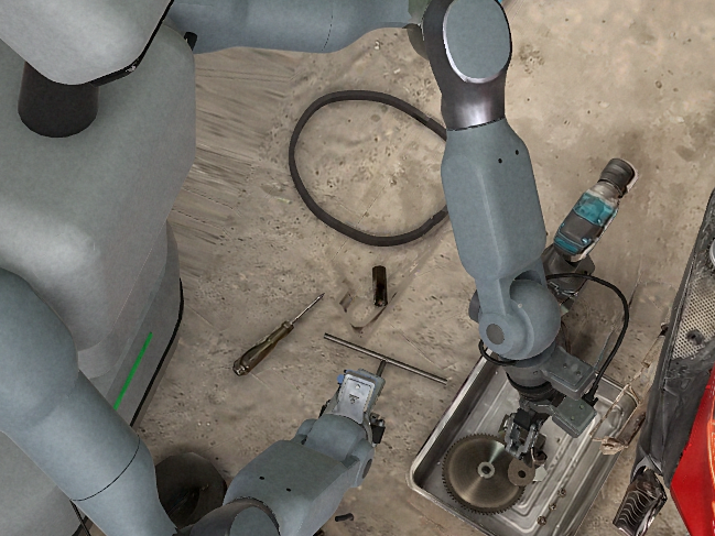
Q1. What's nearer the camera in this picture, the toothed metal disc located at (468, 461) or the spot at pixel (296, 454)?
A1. the spot at pixel (296, 454)

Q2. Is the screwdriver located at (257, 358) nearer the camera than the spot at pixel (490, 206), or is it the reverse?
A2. the spot at pixel (490, 206)

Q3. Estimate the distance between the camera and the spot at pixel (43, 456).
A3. 1.3 meters

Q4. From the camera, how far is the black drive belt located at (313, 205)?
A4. 2.2 meters

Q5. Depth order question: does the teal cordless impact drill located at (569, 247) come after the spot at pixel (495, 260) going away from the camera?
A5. yes

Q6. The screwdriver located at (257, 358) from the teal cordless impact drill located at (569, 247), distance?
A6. 0.5 meters

